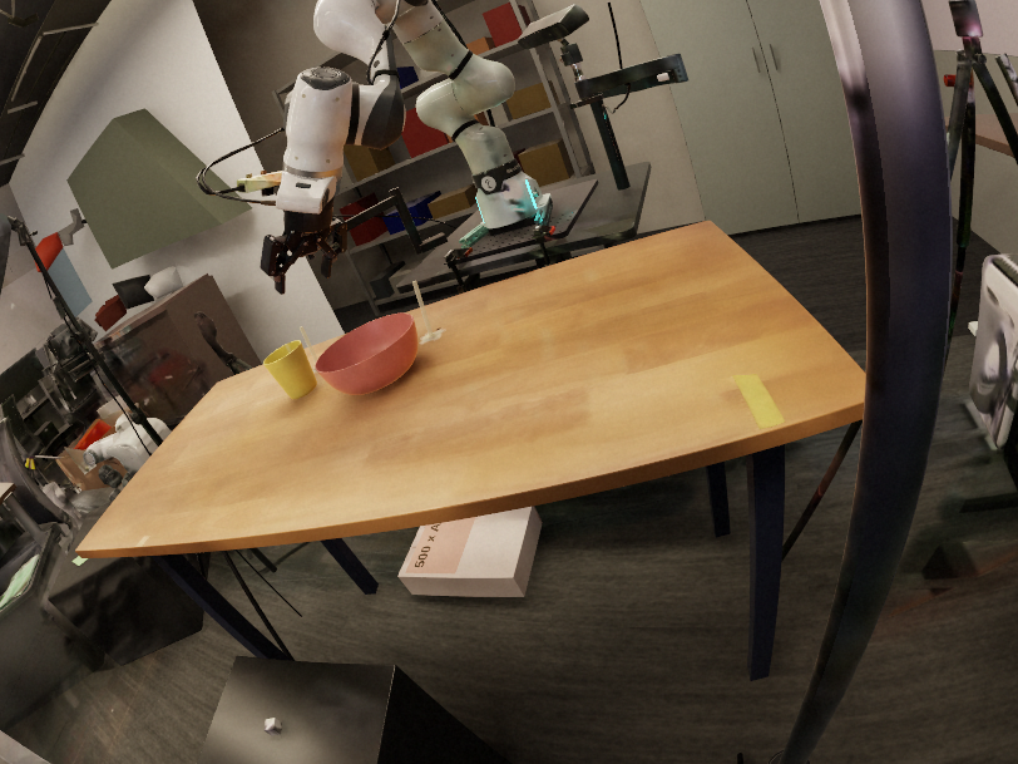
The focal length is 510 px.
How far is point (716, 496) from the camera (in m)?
1.068
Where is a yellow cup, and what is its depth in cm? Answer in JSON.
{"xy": [299, 371], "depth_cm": 81.8}
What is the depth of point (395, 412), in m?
0.666
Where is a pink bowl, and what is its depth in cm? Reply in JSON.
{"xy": [351, 361], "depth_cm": 82.5}
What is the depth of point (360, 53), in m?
0.727
